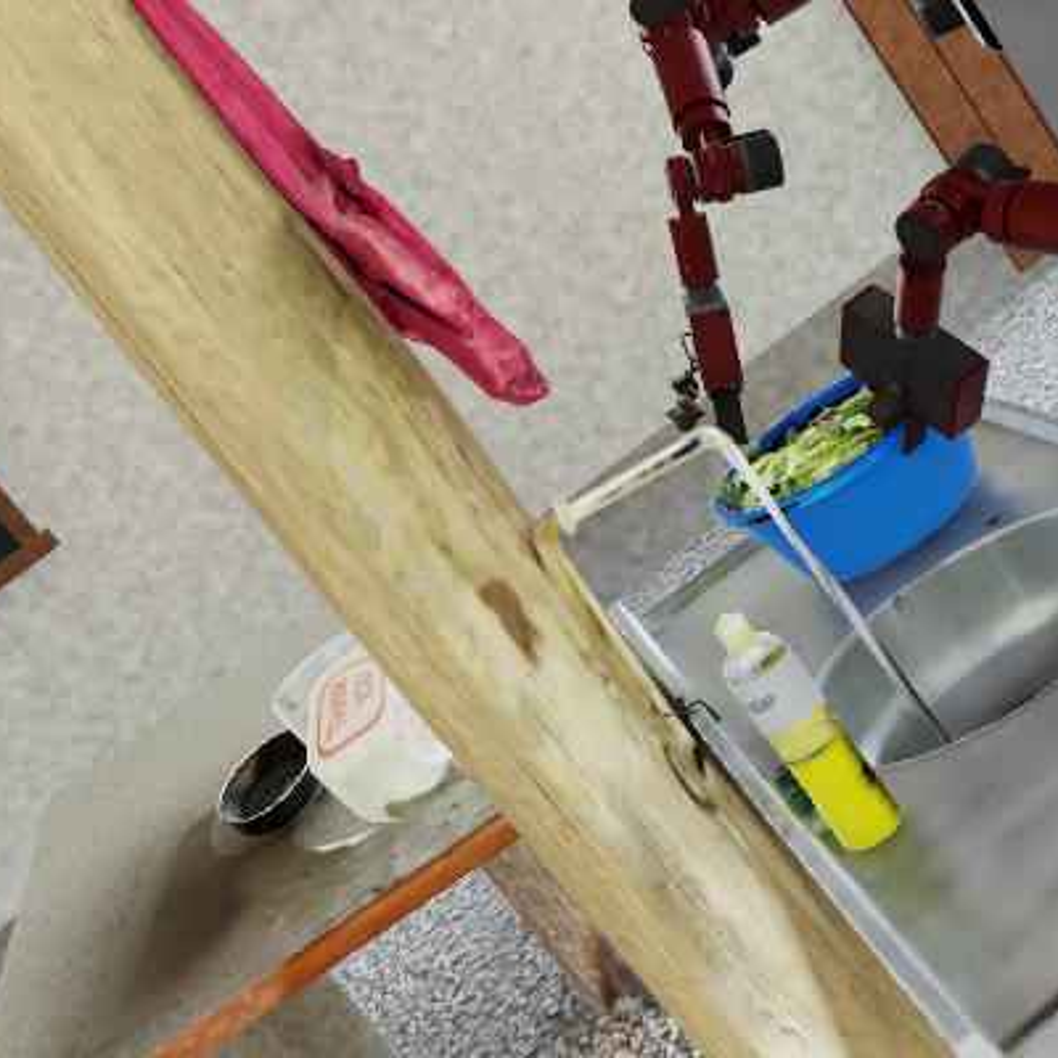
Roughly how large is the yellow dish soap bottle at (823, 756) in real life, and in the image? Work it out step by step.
Real size ≈ 19.7 cm
Edges: (743, 645), (883, 840)
Size in pixels = √((883 − 743)² + (840 − 645)²) = 240 px
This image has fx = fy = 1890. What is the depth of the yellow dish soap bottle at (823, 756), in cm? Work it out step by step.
Depth = focal length × real size ÷ size in pixels = 1890 × 19.7 ÷ 240 = 155.1 cm
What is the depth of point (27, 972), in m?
2.71
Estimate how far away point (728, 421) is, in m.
2.04
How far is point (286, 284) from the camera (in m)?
1.62
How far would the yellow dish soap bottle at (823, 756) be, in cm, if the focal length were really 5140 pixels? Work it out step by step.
Depth = focal length × real size ÷ size in pixels = 5140 × 19.7 ÷ 240 = 421.9 cm
